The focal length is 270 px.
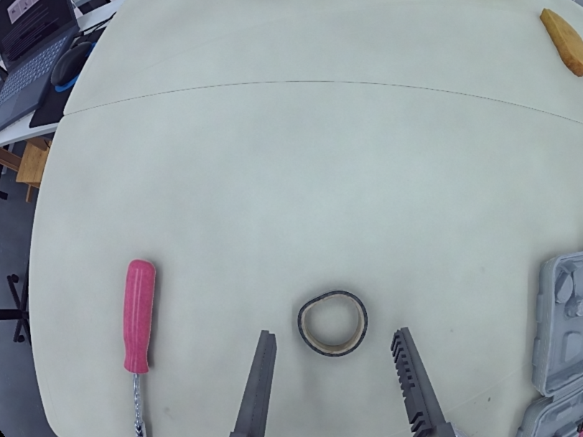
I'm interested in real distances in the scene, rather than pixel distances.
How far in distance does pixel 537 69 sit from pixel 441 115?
0.180 meters

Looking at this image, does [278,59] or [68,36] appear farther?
[68,36]

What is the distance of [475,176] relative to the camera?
0.171 meters

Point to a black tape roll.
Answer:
[354,344]

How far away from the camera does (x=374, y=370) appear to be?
0.510 feet

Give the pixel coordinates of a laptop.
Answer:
(37,83)

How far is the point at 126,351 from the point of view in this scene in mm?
158

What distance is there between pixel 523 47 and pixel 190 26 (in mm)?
394

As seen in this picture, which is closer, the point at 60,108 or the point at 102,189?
the point at 102,189

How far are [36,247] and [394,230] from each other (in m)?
0.354

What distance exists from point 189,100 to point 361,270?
7.75 inches

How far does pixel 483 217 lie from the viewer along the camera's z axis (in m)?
0.165

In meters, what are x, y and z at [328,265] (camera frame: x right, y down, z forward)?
(0.024, 0.031, 0.172)

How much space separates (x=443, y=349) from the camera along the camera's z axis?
15.2 centimetres

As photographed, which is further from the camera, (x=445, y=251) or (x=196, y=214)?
(x=196, y=214)

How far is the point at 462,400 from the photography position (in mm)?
141

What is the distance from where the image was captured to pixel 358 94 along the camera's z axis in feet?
0.633

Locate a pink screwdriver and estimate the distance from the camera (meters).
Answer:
(131, 324), 0.158 meters

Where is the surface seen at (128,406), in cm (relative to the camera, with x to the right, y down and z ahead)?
(-14.5, 16.4, 16.6)

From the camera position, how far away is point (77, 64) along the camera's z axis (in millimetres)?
326
